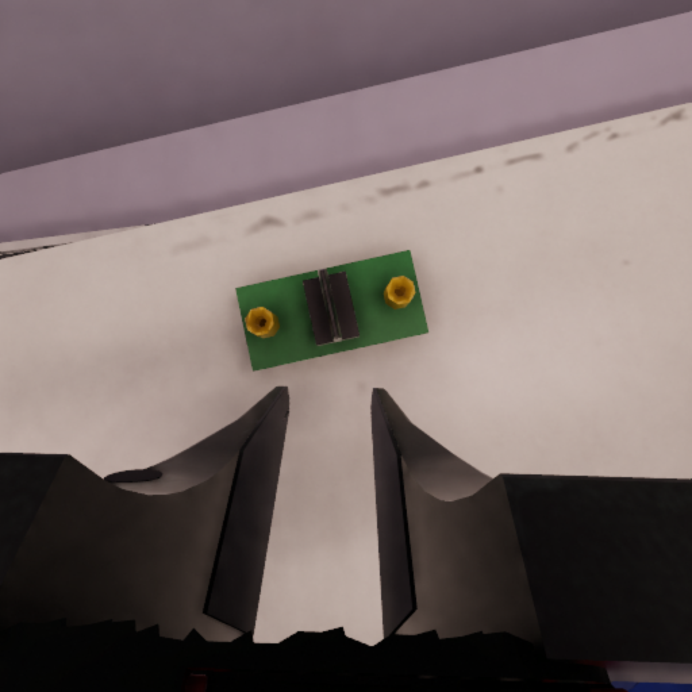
The green rectangular board @ (389, 285) closer than 20 inches to the lens?
=> yes
depth from camera for point (214, 84)
(Unit: inches)
=> 9.8 inches
Compute the depth of point (29, 93) in camera coordinates. (Unit: inches)
=> 8.9 inches
Calculate the distance from point (130, 293) to the green rectangular board @ (389, 285). (Unit: inches)
=> 5.4 inches
